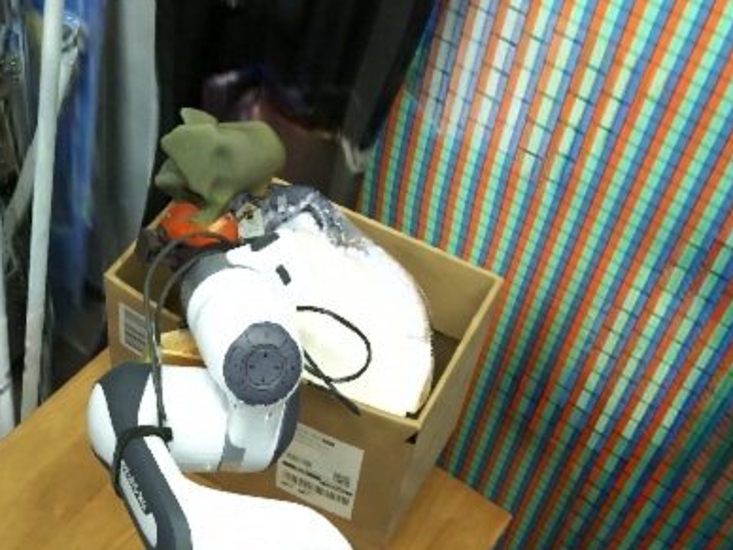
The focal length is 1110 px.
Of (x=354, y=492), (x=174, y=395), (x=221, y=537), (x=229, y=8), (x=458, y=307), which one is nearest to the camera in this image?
(x=221, y=537)

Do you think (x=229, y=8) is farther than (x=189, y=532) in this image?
Yes

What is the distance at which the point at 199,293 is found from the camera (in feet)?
3.328

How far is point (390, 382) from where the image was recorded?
1.228 metres

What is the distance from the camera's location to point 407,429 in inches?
46.18

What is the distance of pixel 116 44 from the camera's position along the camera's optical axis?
6.603 ft

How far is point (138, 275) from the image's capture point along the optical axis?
51.57 inches

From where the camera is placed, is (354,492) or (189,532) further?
(354,492)

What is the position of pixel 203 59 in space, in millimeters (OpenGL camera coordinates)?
(-234, 308, -1595)

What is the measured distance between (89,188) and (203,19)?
77.0 centimetres

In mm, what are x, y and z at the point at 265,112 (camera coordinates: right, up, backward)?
(-147, 236, -1620)

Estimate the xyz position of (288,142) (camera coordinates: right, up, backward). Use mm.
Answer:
(-113, 190, -1596)

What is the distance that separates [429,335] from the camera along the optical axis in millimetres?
1281

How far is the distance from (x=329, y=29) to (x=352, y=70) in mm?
66

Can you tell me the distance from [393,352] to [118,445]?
0.421 meters

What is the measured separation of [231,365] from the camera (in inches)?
36.14

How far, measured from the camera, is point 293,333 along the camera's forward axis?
0.940m

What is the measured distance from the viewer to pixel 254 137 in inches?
47.27

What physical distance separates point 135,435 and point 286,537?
0.185m

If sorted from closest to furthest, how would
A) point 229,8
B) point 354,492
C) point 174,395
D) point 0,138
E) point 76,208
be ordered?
point 174,395 → point 354,492 → point 229,8 → point 0,138 → point 76,208

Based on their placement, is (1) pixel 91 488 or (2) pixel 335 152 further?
(2) pixel 335 152

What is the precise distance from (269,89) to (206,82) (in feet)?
0.332

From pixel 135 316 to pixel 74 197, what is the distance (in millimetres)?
1090
